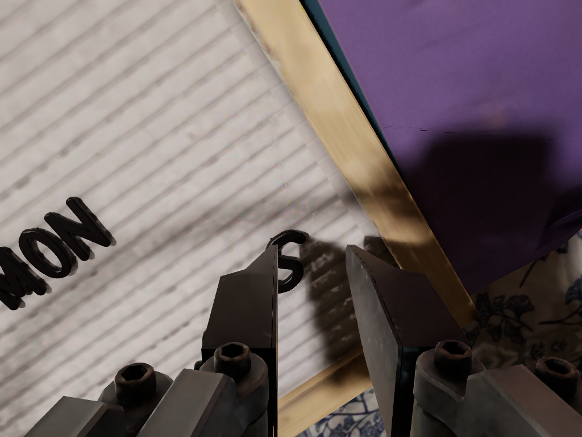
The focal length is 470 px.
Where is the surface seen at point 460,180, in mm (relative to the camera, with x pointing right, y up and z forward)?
(63, 14, 175)

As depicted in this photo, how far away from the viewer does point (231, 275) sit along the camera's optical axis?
0.099 m

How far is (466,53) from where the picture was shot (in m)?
0.157

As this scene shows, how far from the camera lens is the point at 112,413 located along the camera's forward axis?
0.052 meters

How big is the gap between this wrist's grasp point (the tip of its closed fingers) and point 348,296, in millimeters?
40

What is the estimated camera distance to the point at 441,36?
154mm

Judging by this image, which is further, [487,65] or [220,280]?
[487,65]

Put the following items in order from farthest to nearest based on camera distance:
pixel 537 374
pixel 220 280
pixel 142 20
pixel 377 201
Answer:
pixel 377 201 → pixel 142 20 → pixel 220 280 → pixel 537 374

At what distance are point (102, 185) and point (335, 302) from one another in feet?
0.286

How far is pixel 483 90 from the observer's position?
6.35 inches

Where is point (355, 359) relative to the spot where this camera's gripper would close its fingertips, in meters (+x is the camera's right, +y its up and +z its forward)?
(0.018, -0.041, 0.036)

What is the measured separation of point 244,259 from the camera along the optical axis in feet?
0.512

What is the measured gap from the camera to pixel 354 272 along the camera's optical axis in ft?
0.387

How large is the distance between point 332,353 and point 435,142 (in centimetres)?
8.6

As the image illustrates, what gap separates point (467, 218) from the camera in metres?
0.185

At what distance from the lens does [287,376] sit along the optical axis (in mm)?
174

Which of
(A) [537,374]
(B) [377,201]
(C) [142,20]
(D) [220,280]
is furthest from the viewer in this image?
(B) [377,201]

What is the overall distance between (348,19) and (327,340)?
11.1 cm

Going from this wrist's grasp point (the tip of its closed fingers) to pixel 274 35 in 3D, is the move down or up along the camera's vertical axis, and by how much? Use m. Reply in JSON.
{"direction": "up", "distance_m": 0.061}

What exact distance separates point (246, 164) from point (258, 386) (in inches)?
3.59

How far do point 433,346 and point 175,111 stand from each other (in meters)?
0.099

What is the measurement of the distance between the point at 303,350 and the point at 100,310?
7.2 centimetres

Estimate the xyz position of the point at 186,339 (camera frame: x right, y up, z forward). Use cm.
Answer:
(-3.6, -4.2, 16.2)

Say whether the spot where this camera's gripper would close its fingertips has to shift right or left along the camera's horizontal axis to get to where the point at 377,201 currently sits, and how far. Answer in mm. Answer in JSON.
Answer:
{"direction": "right", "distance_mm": 22}

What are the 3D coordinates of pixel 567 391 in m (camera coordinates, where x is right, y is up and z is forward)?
(0.036, -0.023, 0.061)

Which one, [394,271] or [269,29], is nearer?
[394,271]
